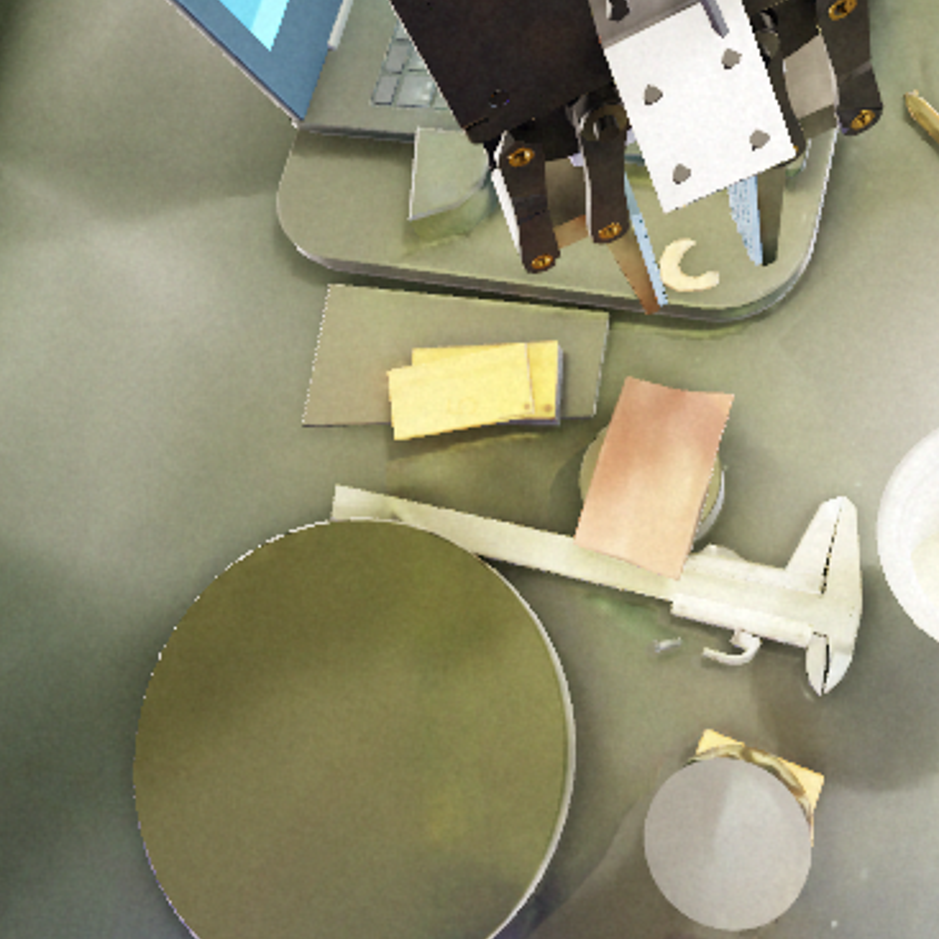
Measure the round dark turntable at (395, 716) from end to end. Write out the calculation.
Real size ≈ 19.4 cm
Edge pixels: (186, 926), (519, 593)
Apparent size = √((519 − 186)² + (926 − 593)²) = 471 px
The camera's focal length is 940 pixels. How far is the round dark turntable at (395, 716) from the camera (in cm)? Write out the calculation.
Distance from the camera = focal length × real size ÷ apparent size = 940 × 19.4 ÷ 471 = 38.7 cm
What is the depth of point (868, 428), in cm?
38.5
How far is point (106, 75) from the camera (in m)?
0.541
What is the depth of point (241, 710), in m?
0.404
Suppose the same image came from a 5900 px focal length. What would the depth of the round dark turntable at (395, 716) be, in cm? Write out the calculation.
Distance from the camera = focal length × real size ÷ apparent size = 5900 × 19.4 ÷ 471 = 243.0 cm
